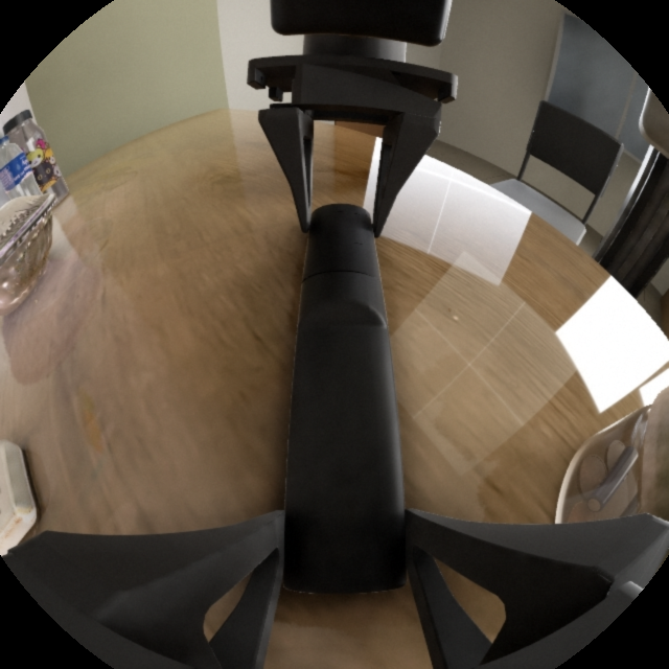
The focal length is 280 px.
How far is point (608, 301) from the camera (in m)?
0.147
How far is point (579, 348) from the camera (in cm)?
12.2
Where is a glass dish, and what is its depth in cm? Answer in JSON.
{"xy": [30, 259], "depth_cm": 13.4}
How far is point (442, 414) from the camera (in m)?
0.104
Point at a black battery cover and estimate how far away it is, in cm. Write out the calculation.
Location: (344, 233)
Opposite edges: (307, 243), (375, 243)
Size in the image = 375 - 307 = 68 px
True size ≈ 3.9 cm
Depth = focal length · true size / size in the image = 280 · 3.9 / 68 = 16.1 cm
